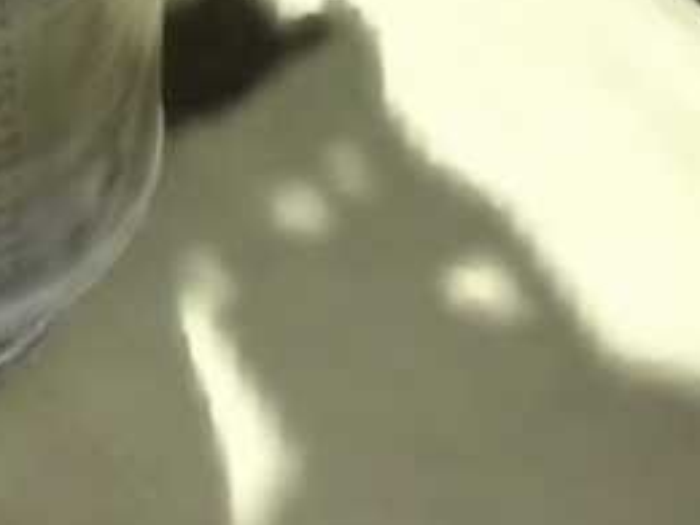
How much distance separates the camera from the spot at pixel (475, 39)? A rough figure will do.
12 inches
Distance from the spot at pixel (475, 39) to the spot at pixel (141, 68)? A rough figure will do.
3 inches
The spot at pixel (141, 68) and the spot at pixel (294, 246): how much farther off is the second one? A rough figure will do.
2 inches
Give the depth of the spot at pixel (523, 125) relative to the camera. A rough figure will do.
12 inches
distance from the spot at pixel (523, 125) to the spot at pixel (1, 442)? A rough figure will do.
3 inches
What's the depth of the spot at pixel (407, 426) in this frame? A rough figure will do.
11 inches
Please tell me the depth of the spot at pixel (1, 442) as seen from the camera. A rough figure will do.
11 inches
